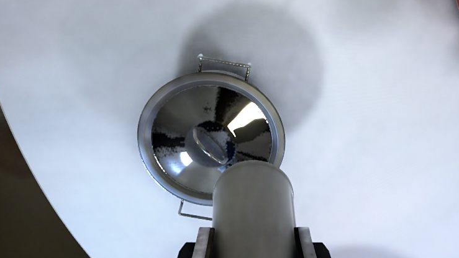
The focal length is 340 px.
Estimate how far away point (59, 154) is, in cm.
28.1
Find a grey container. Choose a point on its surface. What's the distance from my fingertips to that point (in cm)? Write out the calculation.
Where the fingertips would meet: at (254, 240), depth ≈ 15.5 cm
Grey container: at (254, 186), depth ≈ 16.0 cm
Ahead = object depth − fingertip depth = 16.0 − 15.5 = 0.5 cm
Right of the fingertips ≈ 0.0 cm
Down from the fingertips ≈ -2.3 cm
Distance = √(ahead² + right² + down²) = √(0.5² + 0.0² + (-2.3)²) = 2.4 cm
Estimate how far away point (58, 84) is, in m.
0.257
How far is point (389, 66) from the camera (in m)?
0.253
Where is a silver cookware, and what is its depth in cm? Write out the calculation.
Location: (192, 112)
Edges: (147, 168), (268, 99)
Span in pixels = √((268 − 147)² + (168 − 99)²) = 139 px
Physical span ≈ 9.9 cm
Depth = focal length × physical span ÷ span in pixels = 340 × 9.9 ÷ 139 = 24.2 cm
